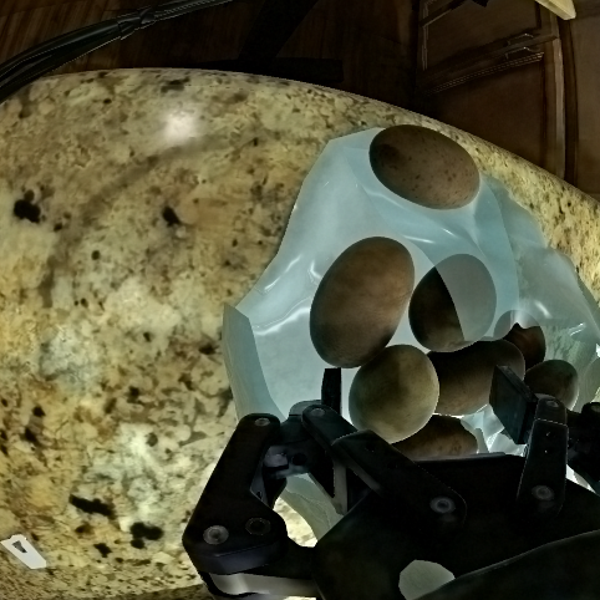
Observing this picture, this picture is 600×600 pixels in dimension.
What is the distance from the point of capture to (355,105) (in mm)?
178

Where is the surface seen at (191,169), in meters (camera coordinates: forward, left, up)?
(0.159, 0.055, 0.064)

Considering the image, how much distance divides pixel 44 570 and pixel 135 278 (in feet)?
0.76

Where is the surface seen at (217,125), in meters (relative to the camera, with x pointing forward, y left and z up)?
(0.158, 0.044, 0.087)

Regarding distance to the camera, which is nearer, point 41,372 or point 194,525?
point 194,525

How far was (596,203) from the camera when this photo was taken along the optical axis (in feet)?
0.94

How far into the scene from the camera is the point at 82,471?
0.16 metres

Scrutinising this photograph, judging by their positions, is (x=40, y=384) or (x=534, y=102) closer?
(x=40, y=384)

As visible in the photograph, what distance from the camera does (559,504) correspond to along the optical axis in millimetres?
52

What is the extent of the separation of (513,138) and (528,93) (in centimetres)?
13.0

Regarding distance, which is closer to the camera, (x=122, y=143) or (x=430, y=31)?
(x=122, y=143)

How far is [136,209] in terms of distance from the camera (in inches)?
6.05

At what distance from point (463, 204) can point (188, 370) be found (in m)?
0.18

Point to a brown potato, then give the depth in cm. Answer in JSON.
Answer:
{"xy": [396, 398], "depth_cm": 15.4}

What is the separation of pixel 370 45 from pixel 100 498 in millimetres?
1445

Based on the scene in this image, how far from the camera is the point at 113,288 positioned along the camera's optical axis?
156 millimetres

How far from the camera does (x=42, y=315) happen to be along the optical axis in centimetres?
14.5

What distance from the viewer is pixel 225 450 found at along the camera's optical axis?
0.306ft
